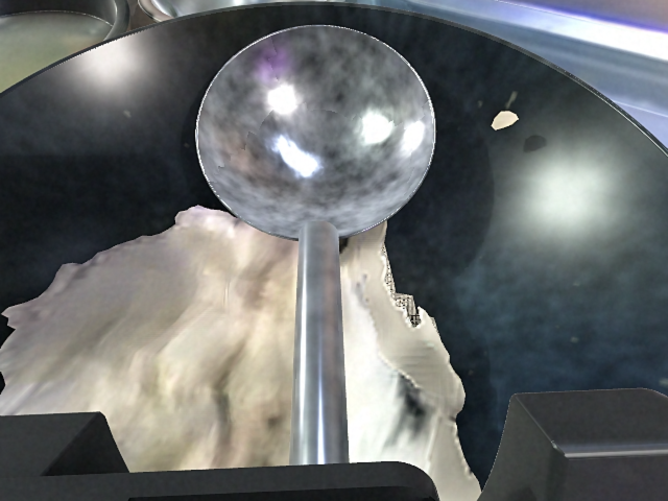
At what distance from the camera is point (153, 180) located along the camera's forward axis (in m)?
0.260

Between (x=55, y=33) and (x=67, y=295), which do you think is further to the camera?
(x=55, y=33)

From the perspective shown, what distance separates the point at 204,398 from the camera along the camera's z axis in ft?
0.645

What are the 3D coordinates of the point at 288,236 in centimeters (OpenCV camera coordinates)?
(-2.2, -0.7, 20.3)

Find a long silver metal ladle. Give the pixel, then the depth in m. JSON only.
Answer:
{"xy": [321, 139], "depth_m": 0.255}

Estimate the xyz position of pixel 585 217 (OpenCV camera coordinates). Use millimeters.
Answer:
(126, -16, 208)

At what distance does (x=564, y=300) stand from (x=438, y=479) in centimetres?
10.4

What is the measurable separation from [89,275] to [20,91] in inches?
4.13

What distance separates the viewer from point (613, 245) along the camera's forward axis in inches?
7.73

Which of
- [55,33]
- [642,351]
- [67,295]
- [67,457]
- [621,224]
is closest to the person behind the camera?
[67,457]

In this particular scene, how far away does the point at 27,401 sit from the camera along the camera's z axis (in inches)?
7.48

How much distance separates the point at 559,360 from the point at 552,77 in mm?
144

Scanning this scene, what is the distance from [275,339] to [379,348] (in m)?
0.055

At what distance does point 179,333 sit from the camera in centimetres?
21.6

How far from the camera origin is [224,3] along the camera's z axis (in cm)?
48.6

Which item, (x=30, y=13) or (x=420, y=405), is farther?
(x=30, y=13)

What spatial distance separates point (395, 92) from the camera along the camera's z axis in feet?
0.775

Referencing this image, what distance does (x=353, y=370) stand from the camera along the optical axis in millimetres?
204
